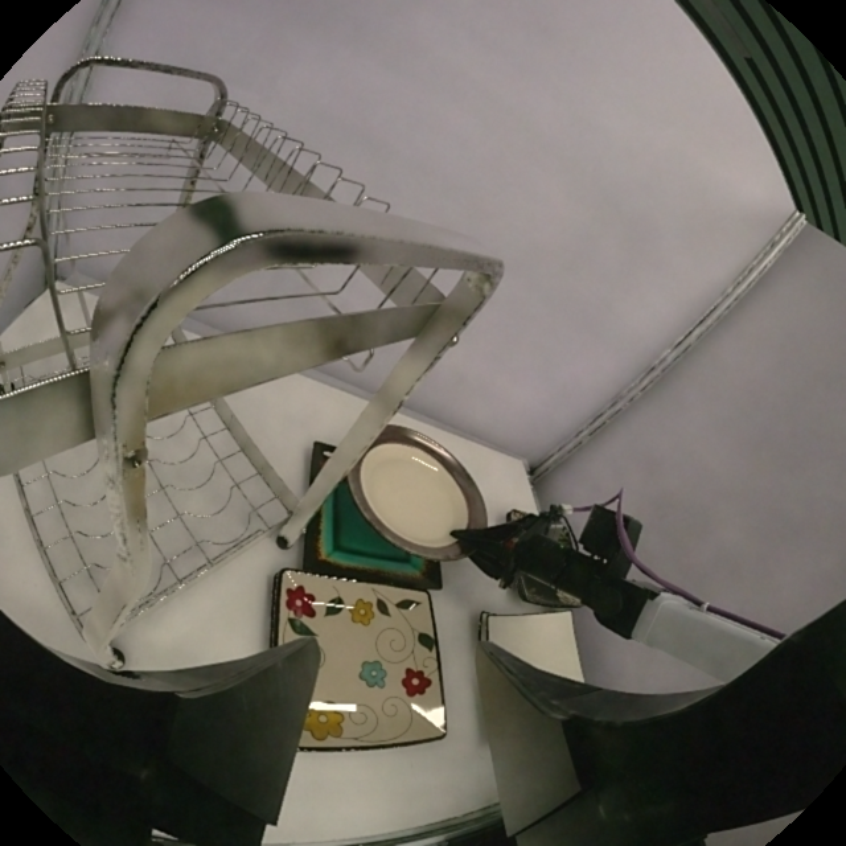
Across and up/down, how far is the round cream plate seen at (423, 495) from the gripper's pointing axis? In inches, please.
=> right: 0.4 in, then down: 7.0 in
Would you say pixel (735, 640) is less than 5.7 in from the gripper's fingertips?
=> no
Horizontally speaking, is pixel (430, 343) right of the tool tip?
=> yes
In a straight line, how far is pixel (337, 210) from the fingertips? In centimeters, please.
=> 12.6 cm
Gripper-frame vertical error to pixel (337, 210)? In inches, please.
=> up: 4.8 in
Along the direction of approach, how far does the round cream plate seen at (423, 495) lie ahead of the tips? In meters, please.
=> 0.379 m
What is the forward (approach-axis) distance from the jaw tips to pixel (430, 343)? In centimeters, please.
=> 16.4 cm
